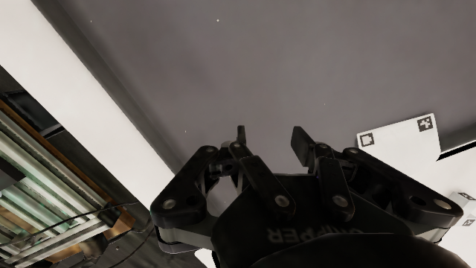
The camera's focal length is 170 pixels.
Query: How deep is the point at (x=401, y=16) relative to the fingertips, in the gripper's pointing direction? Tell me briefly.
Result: Roughly 10 centimeters.
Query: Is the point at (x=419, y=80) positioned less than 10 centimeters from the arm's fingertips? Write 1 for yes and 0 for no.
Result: 0
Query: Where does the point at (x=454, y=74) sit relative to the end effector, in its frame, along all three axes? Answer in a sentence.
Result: That's 28 centimeters right, 4 centimeters up and 10 centimeters forward.
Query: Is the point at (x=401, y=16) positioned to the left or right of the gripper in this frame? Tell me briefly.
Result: Confirmed: right.
